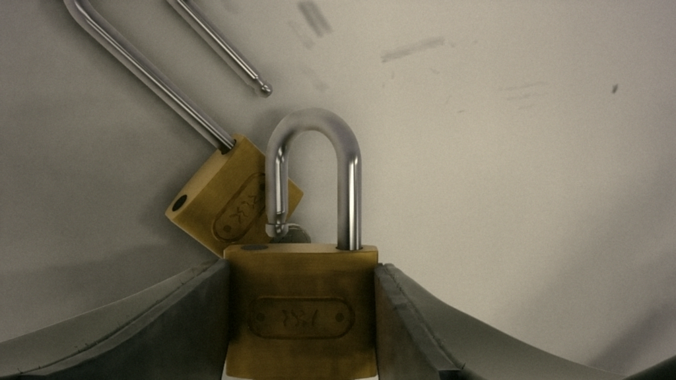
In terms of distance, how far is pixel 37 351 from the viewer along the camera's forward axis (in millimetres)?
60

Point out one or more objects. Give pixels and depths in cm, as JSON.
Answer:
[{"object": "brass padlock", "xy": [329, 285], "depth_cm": 11.8}]

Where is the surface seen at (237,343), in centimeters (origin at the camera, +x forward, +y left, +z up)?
(12.1, 2.4, -3.7)

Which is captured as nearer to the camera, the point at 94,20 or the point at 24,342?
the point at 24,342

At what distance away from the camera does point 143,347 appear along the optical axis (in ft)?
0.232

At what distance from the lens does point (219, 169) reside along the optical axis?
5.23 inches

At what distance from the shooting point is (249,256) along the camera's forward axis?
119mm

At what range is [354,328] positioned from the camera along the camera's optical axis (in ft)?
0.394

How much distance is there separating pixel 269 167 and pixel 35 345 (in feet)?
0.253

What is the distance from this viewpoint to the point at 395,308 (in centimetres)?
8.4

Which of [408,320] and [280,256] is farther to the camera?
[280,256]

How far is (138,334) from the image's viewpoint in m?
0.069

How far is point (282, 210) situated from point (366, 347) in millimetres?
41

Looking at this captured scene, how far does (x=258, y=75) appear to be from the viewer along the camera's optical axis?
141 millimetres

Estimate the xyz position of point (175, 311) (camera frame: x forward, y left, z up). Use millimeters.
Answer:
(84, 27, -20)

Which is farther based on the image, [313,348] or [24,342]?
[313,348]
